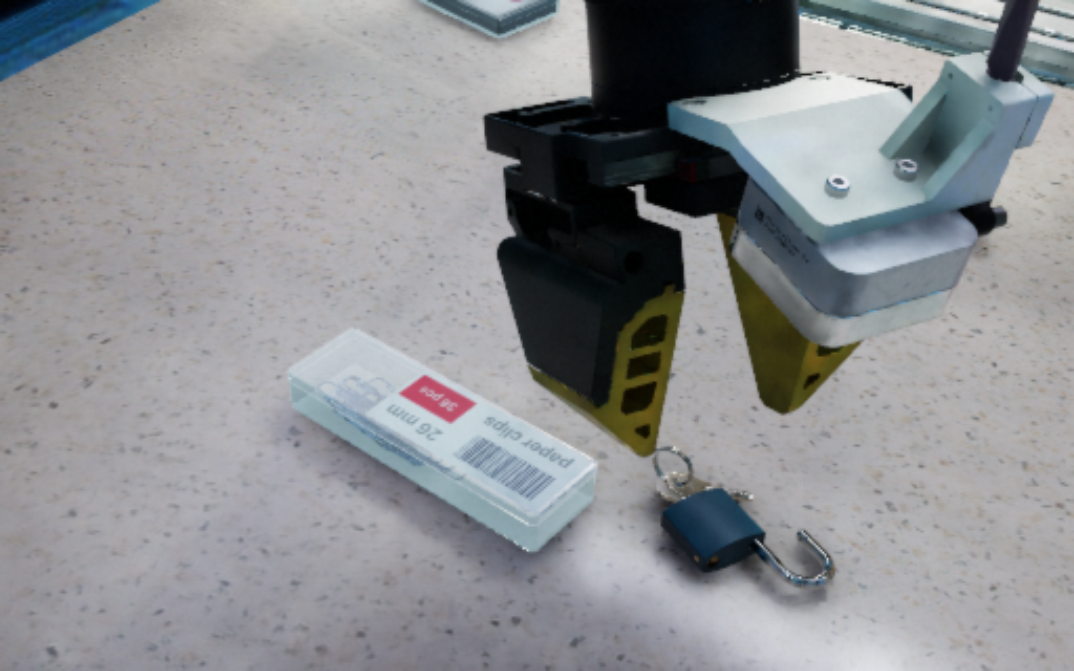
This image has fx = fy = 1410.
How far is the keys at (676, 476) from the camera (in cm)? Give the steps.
True size ≈ 1.6 cm
Edges: (658, 493), (691, 464)
Apparent size = √((691 - 658)² + (493 - 464)²) = 44 px
Distance from the camera = focal length · true size / apparent size = 1410 · 1.6 / 44 = 51.3 cm
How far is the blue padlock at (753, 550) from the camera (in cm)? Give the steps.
True size ≈ 5.6 cm
Edges: (668, 507), (823, 586)
Apparent size = √((823 - 668)² + (586 - 507)²) = 174 px
Distance from the camera = focal length · true size / apparent size = 1410 · 5.6 / 174 = 45.4 cm
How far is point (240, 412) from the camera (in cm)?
51.5
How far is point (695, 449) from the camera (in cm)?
50.4
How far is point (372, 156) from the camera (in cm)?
66.0
